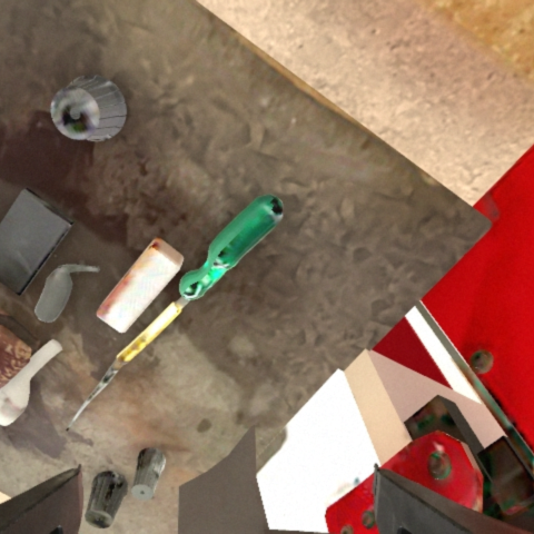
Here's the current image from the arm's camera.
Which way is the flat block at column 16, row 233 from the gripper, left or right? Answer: left
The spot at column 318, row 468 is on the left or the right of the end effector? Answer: right
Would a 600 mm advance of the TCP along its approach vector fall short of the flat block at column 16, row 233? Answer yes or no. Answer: no
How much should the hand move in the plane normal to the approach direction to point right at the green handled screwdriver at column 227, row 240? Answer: right by 9 mm, then up by 54 mm
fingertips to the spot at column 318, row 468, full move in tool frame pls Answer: right by 96 mm, then down by 161 mm, then forward by 251 mm
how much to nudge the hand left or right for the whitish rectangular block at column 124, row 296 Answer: left by 85 mm
